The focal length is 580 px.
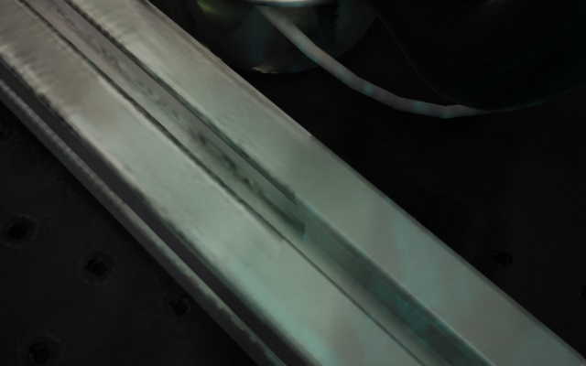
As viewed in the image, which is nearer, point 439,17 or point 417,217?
point 439,17

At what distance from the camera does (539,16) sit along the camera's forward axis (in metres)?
0.092

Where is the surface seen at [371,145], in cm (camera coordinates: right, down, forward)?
(2.7, -1.3, 20.0)

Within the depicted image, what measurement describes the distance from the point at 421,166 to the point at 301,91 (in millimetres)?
51

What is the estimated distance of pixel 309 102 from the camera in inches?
8.16

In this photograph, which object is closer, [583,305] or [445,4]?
[445,4]

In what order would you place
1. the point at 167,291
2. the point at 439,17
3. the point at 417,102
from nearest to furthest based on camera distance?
1. the point at 439,17
2. the point at 167,291
3. the point at 417,102

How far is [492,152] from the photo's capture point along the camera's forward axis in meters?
0.202

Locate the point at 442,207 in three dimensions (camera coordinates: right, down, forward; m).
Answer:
(0.045, 0.007, 0.175)

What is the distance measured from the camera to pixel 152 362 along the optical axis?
0.146m

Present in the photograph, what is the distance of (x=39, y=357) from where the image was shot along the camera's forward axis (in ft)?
0.495

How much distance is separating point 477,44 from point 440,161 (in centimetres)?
9.3

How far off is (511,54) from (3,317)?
0.134 metres

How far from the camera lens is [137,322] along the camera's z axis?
15.1cm

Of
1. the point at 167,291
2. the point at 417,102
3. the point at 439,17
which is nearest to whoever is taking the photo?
the point at 439,17

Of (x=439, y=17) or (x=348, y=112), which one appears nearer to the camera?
(x=439, y=17)

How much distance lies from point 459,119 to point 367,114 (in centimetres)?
3.3

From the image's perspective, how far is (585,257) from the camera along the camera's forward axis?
0.556 ft

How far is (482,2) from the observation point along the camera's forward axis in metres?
0.120

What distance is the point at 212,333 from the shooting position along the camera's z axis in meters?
0.151

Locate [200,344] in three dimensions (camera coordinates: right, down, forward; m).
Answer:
(-0.024, 0.041, 0.149)

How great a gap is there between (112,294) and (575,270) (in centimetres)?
12.9

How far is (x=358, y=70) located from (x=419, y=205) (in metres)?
0.065
